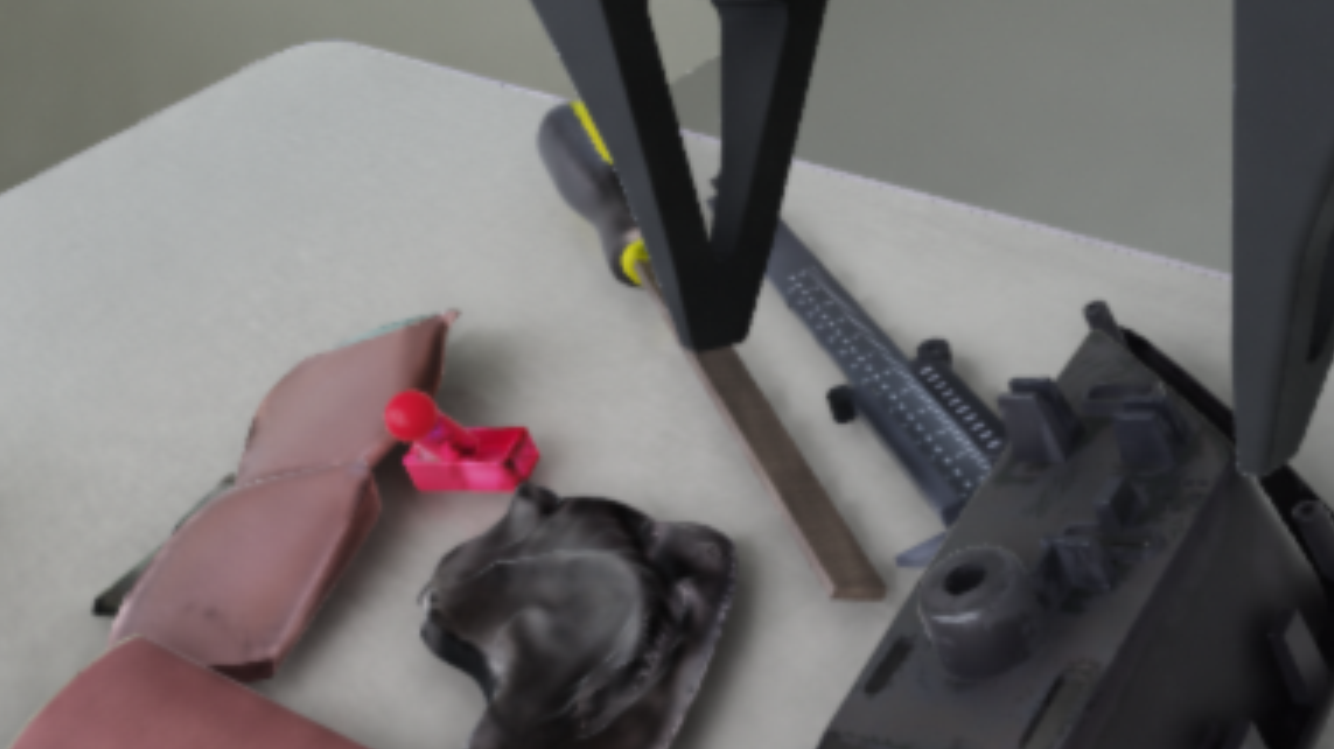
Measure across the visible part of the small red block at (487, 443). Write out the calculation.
Real size ≈ 3.5 cm
Edge pixels: (399, 440), (535, 445)
Size in pixels = √((535 − 399)² + (445 − 440)²) = 136 px
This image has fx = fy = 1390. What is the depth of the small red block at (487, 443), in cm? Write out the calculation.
Distance = focal length × real size / size in pixels = 1390 × 3.5 / 136 = 35.8 cm
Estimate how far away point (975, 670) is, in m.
0.23
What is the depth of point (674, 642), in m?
0.30
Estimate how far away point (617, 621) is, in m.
0.30
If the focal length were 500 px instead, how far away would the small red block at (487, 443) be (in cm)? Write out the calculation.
Distance = focal length × real size / size in pixels = 500 × 3.5 / 136 = 12.9 cm
